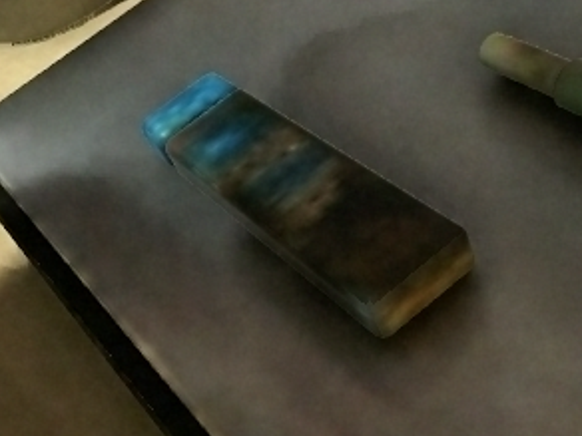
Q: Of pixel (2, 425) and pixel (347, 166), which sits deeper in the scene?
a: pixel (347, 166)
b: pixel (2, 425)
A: b
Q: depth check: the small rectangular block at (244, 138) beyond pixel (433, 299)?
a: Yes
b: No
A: a
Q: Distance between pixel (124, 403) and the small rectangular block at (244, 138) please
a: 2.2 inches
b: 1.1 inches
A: a
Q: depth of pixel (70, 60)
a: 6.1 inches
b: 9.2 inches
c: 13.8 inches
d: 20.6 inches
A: b
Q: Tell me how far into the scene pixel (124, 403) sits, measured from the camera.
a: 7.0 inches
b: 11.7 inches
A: a
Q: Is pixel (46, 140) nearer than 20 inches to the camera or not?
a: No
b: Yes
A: b
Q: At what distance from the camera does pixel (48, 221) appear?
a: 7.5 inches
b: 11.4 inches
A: a
